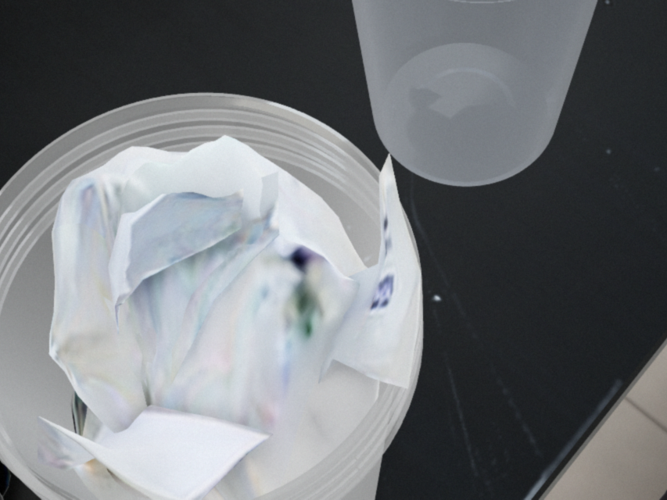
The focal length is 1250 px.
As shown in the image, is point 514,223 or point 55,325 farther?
point 514,223

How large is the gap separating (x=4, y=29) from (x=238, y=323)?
229mm

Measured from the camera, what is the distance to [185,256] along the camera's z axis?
0.802 feet

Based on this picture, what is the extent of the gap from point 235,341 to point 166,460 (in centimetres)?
3.3

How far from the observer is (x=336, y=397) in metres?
0.26

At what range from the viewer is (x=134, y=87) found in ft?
1.40

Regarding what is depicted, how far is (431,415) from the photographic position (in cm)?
36.7

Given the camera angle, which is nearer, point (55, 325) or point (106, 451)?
point (106, 451)

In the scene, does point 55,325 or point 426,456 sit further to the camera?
point 426,456

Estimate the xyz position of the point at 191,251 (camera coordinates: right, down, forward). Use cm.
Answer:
(-2.8, 0.0, 24.5)

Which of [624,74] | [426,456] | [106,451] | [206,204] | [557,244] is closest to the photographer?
[106,451]

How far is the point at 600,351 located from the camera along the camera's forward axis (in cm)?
37.2

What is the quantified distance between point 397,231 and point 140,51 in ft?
0.74

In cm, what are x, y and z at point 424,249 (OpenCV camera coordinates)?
(2.9, 0.0, 39.1)

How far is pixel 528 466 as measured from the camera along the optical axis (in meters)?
0.36

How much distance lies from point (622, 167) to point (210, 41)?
0.481 feet

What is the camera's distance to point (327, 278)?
25.4 centimetres

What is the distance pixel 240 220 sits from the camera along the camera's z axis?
251mm

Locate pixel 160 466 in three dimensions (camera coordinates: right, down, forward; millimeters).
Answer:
(-31, 39, 226)

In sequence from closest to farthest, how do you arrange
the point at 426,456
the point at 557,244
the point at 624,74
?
1. the point at 426,456
2. the point at 557,244
3. the point at 624,74

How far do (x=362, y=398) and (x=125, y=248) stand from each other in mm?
58

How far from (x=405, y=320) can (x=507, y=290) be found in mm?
166

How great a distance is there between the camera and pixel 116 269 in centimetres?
25.0
